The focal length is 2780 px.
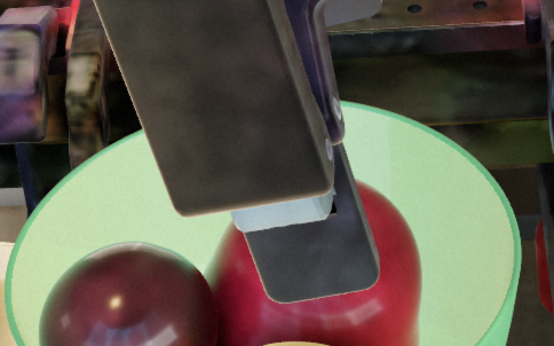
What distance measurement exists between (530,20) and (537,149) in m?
0.050

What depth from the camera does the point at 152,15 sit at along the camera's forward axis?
1.461ft

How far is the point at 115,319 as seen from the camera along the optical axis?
81.0 cm

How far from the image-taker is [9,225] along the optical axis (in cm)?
196.0

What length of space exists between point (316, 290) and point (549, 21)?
535 millimetres

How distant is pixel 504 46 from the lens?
1082mm

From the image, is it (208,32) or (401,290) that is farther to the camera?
(401,290)

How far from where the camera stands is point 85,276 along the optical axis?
821mm

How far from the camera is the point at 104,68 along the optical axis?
1043 millimetres

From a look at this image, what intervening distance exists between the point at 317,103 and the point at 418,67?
59.7 centimetres

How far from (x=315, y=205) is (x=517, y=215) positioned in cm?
193.4

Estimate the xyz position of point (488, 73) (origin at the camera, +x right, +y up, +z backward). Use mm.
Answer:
(81, 38, -1072)

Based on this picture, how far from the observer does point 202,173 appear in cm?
46.7

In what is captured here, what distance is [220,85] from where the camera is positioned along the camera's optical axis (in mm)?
454

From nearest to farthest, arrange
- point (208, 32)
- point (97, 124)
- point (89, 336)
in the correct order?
point (208, 32), point (89, 336), point (97, 124)

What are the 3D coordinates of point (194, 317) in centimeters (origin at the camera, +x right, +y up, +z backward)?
(-2.4, -4.3, -81.8)

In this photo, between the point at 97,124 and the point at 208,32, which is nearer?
the point at 208,32

